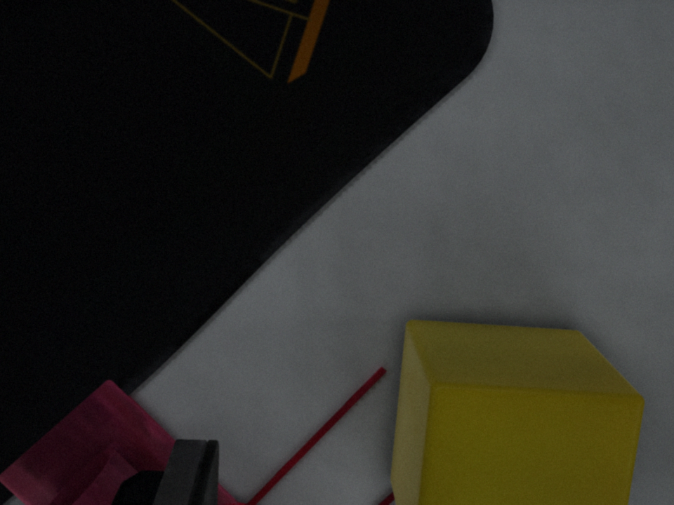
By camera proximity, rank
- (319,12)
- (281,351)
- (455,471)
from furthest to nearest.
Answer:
1. (281,351)
2. (319,12)
3. (455,471)

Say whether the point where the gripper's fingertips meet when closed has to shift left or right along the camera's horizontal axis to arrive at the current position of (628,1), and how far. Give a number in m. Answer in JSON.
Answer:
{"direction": "right", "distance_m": 0.052}

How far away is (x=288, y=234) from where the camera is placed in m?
0.247

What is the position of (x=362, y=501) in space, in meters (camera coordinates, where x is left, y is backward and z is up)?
(-0.007, -0.269, -0.072)

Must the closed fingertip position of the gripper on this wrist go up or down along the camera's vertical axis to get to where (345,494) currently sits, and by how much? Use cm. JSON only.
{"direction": "down", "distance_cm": 3.2}

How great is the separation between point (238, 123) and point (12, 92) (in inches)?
2.28

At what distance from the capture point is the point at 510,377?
21.6cm

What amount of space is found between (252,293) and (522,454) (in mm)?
85

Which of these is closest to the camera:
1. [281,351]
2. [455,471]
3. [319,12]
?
[455,471]

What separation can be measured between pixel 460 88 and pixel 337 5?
3.9 cm

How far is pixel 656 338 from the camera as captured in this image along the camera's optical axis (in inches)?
10.31

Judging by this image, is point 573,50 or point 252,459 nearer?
point 573,50

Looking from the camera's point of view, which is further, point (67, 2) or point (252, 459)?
point (252, 459)

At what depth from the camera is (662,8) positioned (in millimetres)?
241

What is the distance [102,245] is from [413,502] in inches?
4.10

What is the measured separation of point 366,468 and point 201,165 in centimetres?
9.9

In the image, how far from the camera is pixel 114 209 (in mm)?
243

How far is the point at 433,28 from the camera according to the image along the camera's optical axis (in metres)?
0.237

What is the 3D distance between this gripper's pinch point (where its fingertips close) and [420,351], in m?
0.069

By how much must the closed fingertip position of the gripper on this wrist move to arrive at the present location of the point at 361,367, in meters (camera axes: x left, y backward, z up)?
(0.016, -0.096, 0.006)

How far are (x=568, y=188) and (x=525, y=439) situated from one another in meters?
0.074

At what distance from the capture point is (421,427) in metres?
0.218

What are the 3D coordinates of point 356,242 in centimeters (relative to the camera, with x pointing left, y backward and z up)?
(-0.5, -25.1, 0.3)

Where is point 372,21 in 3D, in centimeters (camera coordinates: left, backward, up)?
(-0.9, -23.6, 5.9)

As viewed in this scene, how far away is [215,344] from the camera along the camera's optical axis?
0.256 metres

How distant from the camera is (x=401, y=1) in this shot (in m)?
0.235

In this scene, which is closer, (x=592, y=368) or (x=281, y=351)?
(x=592, y=368)
